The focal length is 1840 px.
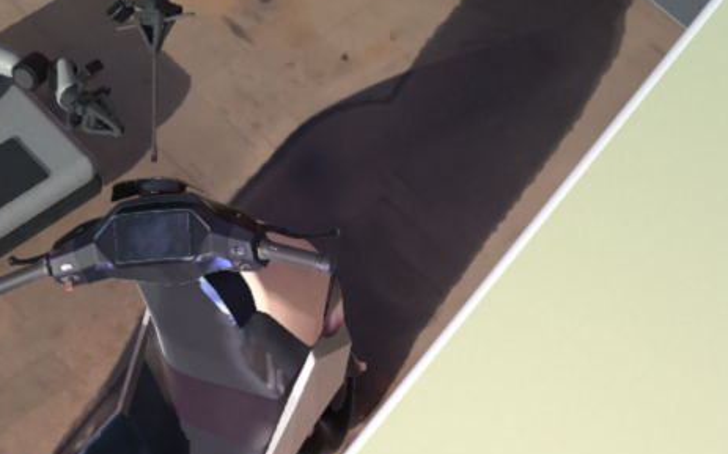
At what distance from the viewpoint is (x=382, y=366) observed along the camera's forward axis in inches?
180.86

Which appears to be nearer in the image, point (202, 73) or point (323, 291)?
point (323, 291)

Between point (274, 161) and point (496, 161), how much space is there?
0.606 metres

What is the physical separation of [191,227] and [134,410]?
74.1 cm

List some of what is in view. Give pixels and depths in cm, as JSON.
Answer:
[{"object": "scooter handlebar", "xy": [151, 225], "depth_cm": 348.2}]

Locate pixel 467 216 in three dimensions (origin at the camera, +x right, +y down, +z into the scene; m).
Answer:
(0.276, -0.029, 4.880)

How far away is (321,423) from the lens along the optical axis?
4224mm

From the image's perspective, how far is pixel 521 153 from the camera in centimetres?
501.9

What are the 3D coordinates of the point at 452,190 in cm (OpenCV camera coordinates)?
(23.6, -9.7, 491.8)

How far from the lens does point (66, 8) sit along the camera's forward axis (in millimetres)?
5072

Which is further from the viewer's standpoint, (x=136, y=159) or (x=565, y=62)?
(x=565, y=62)

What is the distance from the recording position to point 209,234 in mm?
3446

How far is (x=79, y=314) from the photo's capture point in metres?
4.552

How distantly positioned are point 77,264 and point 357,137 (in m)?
1.577

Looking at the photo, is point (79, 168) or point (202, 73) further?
point (202, 73)

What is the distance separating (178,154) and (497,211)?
861 millimetres

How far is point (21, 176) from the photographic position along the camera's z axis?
14.776 feet

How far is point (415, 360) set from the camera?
4617 mm
